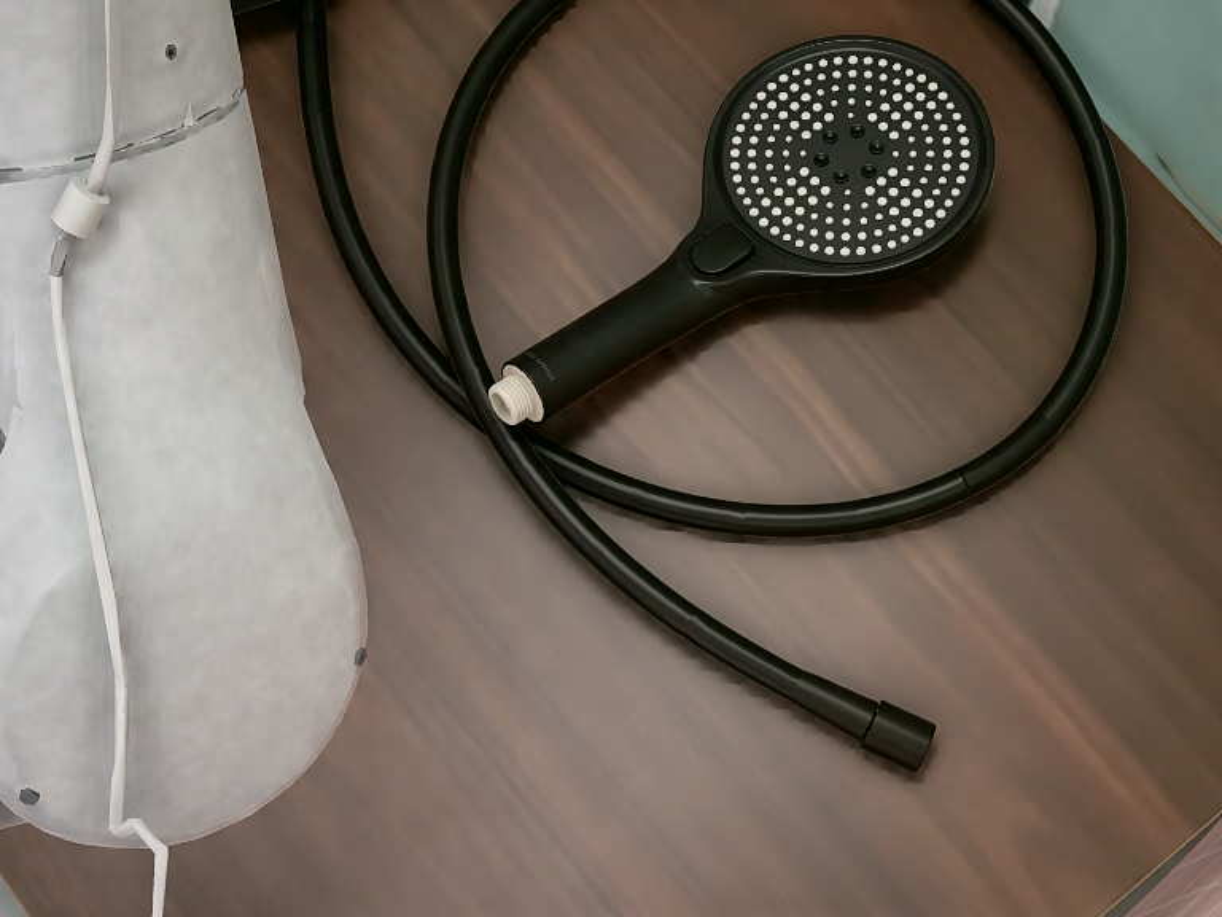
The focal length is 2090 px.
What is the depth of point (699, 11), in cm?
99.2
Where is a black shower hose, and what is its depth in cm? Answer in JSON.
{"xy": [802, 686], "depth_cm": 86.8}
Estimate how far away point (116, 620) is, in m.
0.454
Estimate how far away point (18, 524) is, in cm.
45.5
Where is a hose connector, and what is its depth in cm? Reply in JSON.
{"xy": [909, 744], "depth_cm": 86.1}
